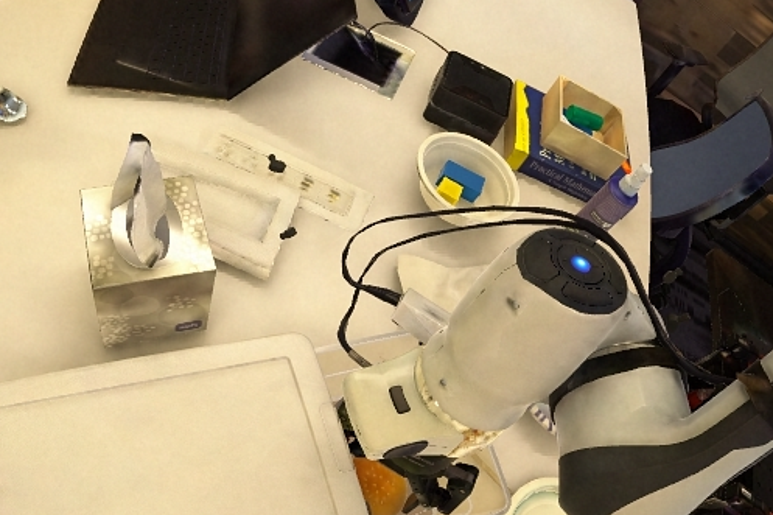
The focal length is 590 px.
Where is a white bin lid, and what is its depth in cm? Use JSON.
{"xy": [154, 451], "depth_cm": 43.0}
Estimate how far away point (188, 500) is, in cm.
41.7
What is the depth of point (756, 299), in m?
0.72
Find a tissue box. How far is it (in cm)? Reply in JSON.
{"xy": [174, 285], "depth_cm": 50.9}
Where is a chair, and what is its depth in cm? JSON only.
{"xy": [716, 157], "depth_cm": 124.1}
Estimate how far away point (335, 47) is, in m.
0.91
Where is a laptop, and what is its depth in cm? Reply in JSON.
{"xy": [215, 24], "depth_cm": 83.9}
